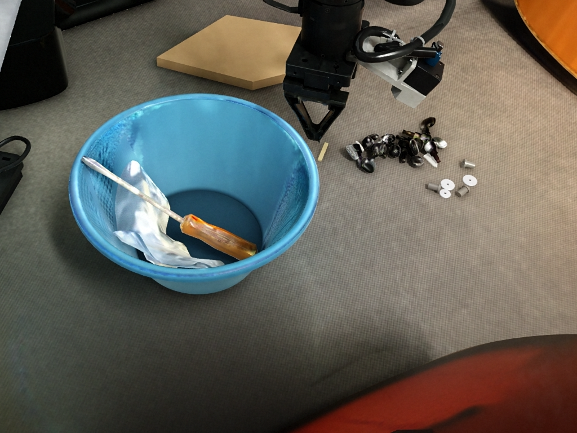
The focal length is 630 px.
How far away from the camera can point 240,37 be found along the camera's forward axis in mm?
928

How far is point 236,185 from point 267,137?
0.08 metres

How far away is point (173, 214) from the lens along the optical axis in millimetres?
648

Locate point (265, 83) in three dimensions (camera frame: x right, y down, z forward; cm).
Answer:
(-3.3, -18.5, 88.3)

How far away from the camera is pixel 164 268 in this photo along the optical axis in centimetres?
54.4

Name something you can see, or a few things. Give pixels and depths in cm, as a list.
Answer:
- orange screwdriver (194,230): 65.2 cm
- glossy black rounded knob (365,163): 79.8 cm
- board (244,42): 92.2 cm

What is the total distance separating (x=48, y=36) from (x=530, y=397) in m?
0.66

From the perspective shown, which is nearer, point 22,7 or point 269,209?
point 269,209

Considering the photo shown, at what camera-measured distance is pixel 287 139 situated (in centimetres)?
66.5

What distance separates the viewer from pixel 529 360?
1.465 ft

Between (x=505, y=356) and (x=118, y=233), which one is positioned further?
(x=118, y=233)

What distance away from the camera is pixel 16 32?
755 mm

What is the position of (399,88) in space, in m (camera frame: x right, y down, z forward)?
(0.109, -0.125, 0.623)

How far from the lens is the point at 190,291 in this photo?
65.3 centimetres

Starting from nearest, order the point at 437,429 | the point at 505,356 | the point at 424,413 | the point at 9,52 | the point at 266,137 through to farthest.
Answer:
the point at 437,429
the point at 424,413
the point at 505,356
the point at 266,137
the point at 9,52

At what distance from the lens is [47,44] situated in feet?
2.52

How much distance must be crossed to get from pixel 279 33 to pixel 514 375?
2.169ft

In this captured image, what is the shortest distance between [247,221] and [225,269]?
0.19m
